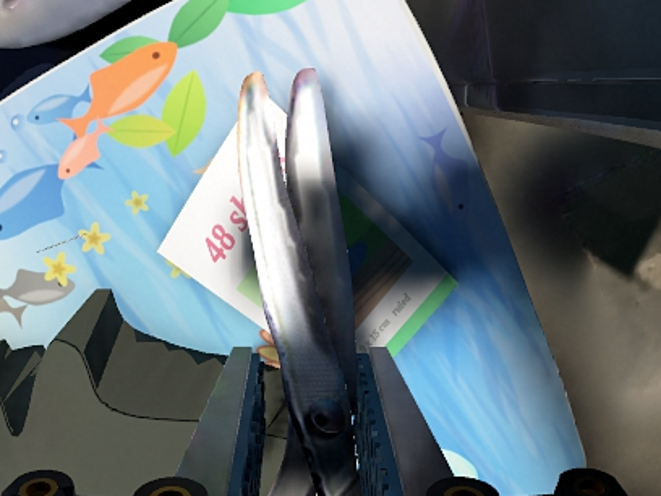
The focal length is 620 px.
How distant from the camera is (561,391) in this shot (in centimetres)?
36.7

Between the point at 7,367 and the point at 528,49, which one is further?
the point at 7,367

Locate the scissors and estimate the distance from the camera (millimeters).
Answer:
(324, 326), 140 millimeters

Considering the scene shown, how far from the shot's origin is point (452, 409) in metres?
0.366

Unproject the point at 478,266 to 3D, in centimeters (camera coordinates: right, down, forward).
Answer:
(8.4, 1.0, 34.5)

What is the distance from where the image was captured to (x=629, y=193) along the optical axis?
2.968 feet

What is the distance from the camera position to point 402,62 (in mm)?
316

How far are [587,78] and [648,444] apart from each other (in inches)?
40.64

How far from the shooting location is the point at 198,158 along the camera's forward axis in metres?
0.322

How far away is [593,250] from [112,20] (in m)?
0.771

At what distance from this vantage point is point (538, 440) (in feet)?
1.231

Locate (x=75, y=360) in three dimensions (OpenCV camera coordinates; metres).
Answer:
(-0.126, 0.054, 0.282)

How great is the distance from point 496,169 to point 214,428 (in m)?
0.836

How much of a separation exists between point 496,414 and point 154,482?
0.322 metres

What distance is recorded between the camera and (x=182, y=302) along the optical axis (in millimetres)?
341

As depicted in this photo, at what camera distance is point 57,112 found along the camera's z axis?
12.27 inches

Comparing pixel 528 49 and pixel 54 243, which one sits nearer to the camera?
pixel 528 49
